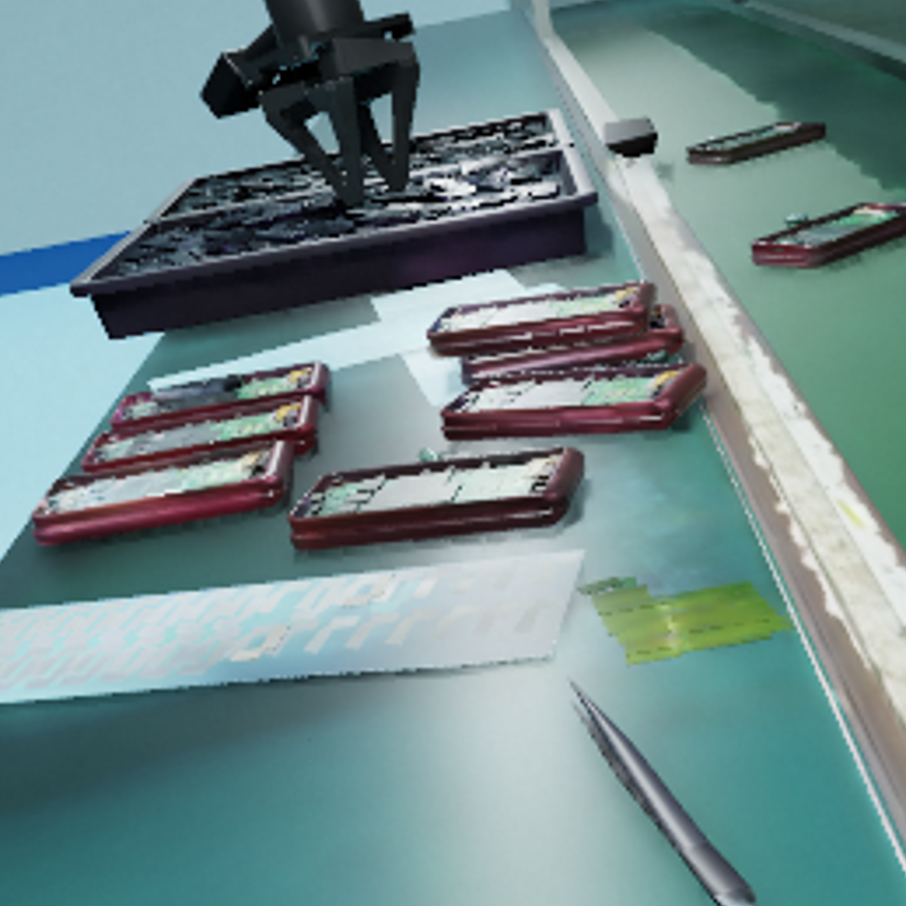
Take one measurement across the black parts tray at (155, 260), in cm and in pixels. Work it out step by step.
Real size ≈ 34.2 cm
Edges: (70, 293), (597, 194)
Apparent size = sqrt((597 - 70)^2 + (293 - 194)^2) = 536 px
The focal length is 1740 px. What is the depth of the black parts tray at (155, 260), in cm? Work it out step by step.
Distance from the camera = focal length * real size / apparent size = 1740 * 34.2 / 536 = 111.0 cm
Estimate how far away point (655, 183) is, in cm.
130.7
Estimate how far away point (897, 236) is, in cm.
105.1
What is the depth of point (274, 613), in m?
0.608
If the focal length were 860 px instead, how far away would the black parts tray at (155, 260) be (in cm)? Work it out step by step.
Distance from the camera = focal length * real size / apparent size = 860 * 34.2 / 536 = 54.9 cm
